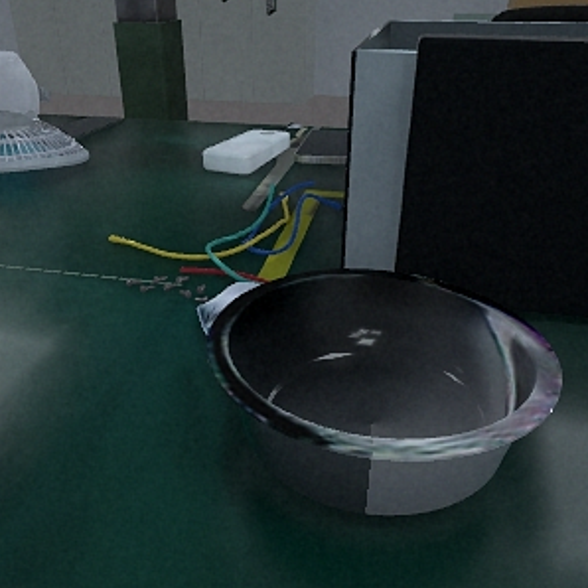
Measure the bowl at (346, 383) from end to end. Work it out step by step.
Actual size ≈ 15.6 cm
Endpoints: (225, 391), (560, 391)
Size in pixels = 560 − 225 = 335 px
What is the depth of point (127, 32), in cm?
155.6
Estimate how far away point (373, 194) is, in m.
0.47
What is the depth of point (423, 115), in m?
0.40
